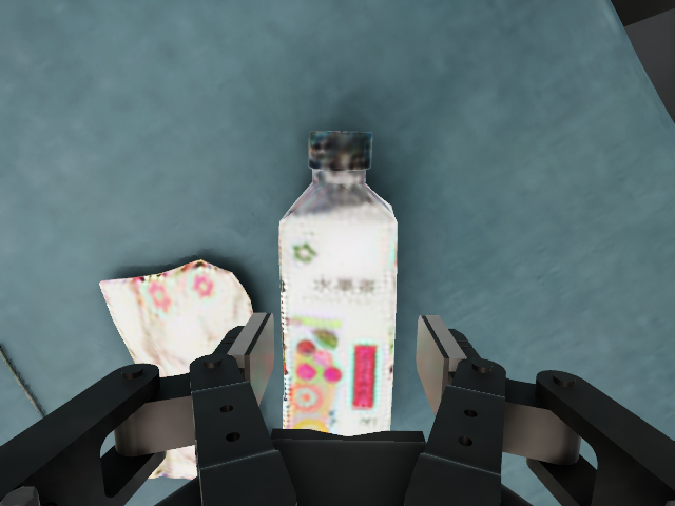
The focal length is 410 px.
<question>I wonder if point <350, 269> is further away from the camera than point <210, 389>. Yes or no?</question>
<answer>Yes</answer>
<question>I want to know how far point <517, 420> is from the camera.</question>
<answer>10.1 cm from the camera.</answer>
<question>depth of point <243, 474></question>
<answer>Roughly 6.0 cm.</answer>
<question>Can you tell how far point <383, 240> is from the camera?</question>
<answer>Its depth is about 19.4 cm.</answer>
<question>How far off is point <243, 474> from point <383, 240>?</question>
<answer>14.4 cm or so.</answer>
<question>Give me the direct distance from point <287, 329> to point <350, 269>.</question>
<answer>roughly 4.5 cm</answer>
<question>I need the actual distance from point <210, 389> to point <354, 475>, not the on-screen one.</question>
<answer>I'd say 3.5 cm.</answer>
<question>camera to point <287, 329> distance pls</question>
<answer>20.8 cm or so.</answer>
